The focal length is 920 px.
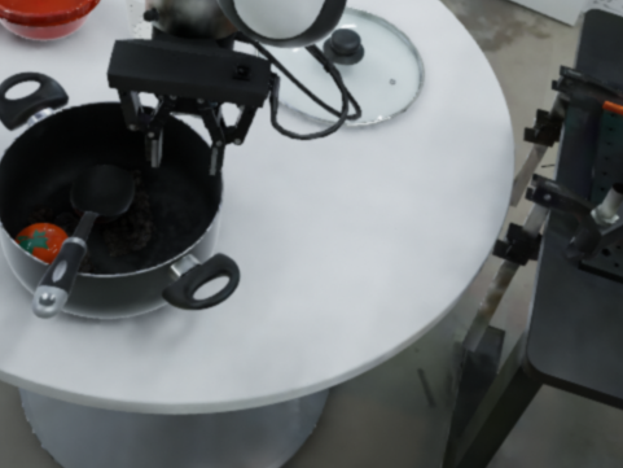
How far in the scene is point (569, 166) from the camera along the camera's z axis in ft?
3.462

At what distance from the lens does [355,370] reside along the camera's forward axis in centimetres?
105.0

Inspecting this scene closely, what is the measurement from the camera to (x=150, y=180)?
45.56 inches

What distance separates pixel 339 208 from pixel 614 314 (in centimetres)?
38.2

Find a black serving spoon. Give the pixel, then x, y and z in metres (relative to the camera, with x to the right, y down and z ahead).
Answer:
[102,204], at (-0.248, -0.037, 1.118)

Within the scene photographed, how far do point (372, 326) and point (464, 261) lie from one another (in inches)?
6.23

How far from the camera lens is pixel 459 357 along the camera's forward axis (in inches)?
75.66

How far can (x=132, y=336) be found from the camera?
103.3cm

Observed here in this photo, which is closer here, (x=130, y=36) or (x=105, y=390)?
(x=105, y=390)

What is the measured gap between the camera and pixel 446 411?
1.845 metres

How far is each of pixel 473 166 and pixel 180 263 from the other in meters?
0.466

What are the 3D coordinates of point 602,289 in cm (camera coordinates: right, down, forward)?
(30.6, 5.9, 95.5)

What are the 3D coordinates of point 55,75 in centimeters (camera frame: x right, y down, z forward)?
(-34.2, -21.2, 124.5)

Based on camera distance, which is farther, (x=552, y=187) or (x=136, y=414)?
(x=136, y=414)

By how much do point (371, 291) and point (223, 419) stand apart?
0.739m

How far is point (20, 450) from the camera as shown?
5.567ft

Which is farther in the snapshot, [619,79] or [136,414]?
[136,414]

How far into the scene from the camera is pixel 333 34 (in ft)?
4.211
